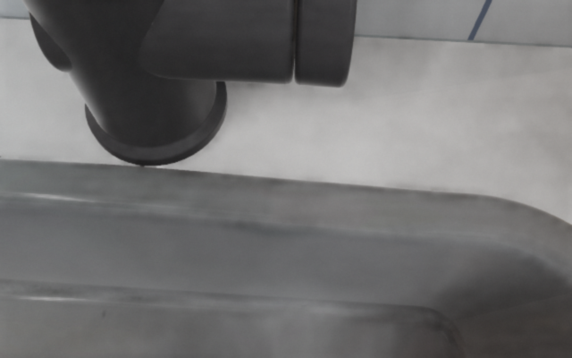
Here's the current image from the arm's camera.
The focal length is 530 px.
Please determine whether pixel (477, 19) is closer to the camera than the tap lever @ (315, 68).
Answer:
No
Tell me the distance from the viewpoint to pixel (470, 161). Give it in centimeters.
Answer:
13.6 cm
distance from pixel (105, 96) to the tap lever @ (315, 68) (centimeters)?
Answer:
4.5 cm
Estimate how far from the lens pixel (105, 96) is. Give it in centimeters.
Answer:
11.1 cm
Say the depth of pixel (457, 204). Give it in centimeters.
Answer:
12.4 cm
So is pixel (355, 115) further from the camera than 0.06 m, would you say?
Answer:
Yes
